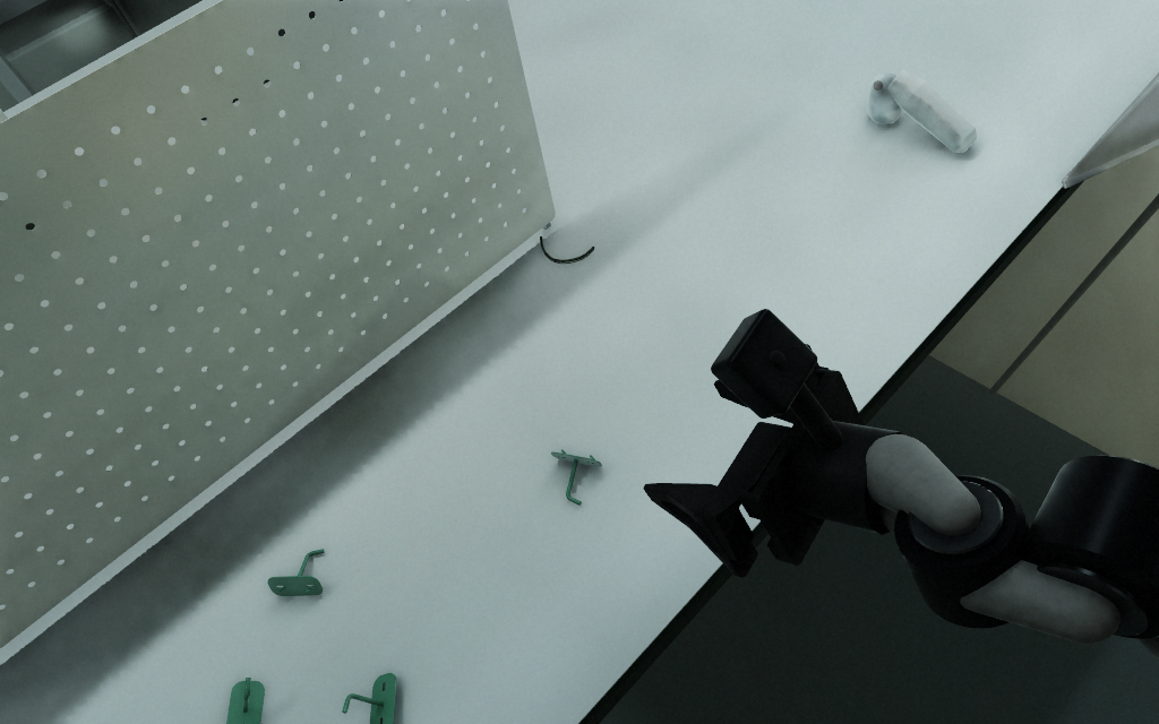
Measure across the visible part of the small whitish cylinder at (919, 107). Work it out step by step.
Actual span ≈ 11.9 cm
Endpoints: (869, 88), (975, 128)
Apparent span = √((975 - 869)² + (128 - 88)²) = 113 px
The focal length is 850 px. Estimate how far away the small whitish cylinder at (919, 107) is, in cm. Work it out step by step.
Depth = focal length × actual span / apparent span = 850 × 11.9 / 113 = 89.5 cm
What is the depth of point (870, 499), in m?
0.449
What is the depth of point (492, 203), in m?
0.832
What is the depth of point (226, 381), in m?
0.718
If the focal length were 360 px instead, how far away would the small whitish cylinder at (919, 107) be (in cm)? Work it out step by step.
Depth = focal length × actual span / apparent span = 360 × 11.9 / 113 = 37.9 cm
